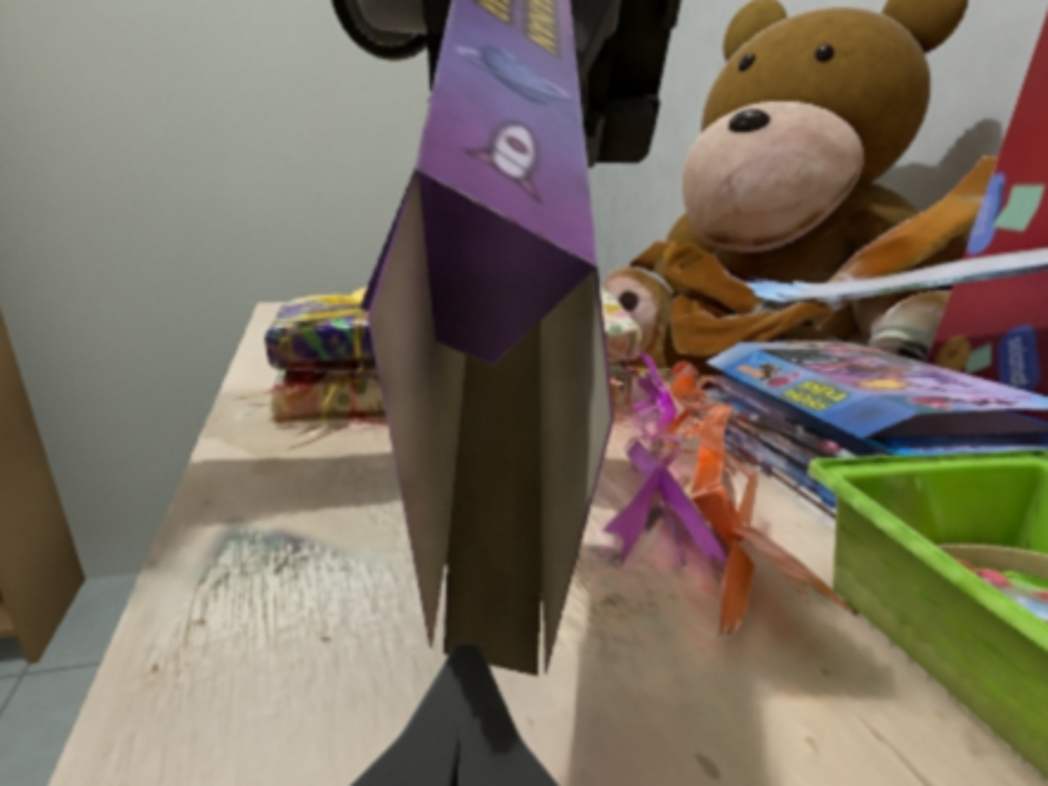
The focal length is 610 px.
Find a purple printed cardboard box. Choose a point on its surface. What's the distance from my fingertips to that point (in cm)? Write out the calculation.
Where the fingertips would meet: pixel (466, 672), depth ≈ 11.3 cm
Purple printed cardboard box: pixel (513, 197), depth ≈ 9.1 cm
Ahead = object depth - fingertip depth = 9.1 - 11.3 = -2.2 cm
Right of the fingertips ≈ 0.7 cm
Down from the fingertips ≈ -7.8 cm
Distance = sqrt(ahead^2 + right^2 + down^2) = sqrt((-2.2)^2 + 0.7^2 + (-7.8)^2) = 8.1 cm
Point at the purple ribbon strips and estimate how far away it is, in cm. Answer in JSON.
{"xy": [645, 463], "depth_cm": 41.2}
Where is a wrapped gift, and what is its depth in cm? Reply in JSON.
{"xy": [300, 388], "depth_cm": 49.8}
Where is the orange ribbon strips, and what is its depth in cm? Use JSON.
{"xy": [728, 525], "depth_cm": 35.2}
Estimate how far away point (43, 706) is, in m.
1.24
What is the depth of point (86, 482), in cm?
152.4
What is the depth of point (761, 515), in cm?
38.8
